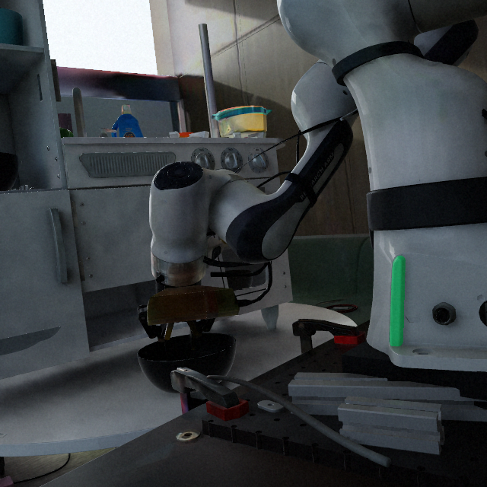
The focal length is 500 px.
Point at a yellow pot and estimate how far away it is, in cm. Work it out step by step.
Position in the image: (246, 125)
Edges: (217, 121), (266, 121)
Size in pixels = 266 - 217 = 49 px
Real size ≈ 11.9 cm
Depth = focal length · real size / size in pixels = 500 · 11.9 / 49 = 121.4 cm
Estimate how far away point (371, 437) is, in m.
0.348
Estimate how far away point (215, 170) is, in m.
0.763
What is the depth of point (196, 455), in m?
0.391
